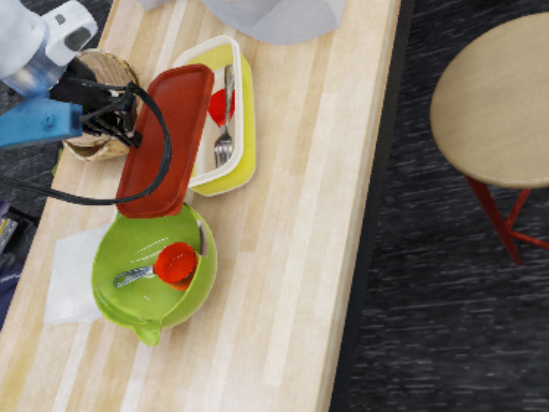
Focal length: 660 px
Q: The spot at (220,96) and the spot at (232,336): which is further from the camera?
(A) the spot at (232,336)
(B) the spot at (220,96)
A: B
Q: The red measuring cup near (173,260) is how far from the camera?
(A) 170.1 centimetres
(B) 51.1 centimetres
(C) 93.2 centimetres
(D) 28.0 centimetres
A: C
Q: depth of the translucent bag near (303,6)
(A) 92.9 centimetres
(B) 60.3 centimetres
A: A
